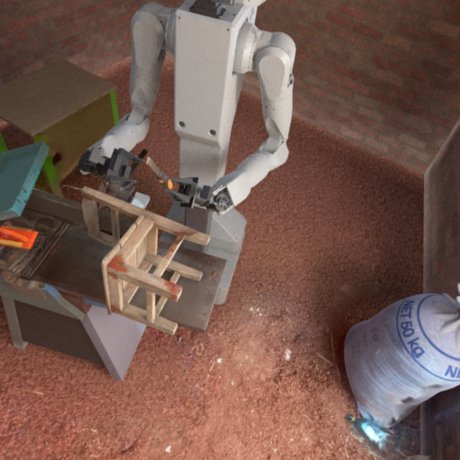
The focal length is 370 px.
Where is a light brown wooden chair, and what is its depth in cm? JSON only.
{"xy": [121, 278], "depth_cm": 114.1}
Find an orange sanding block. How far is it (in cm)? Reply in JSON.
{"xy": [22, 235], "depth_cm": 144.6}
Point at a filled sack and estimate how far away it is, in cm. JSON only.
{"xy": [427, 341], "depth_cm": 161.0}
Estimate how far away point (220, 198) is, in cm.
124.9
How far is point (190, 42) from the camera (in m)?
1.12
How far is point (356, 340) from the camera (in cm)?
199.8
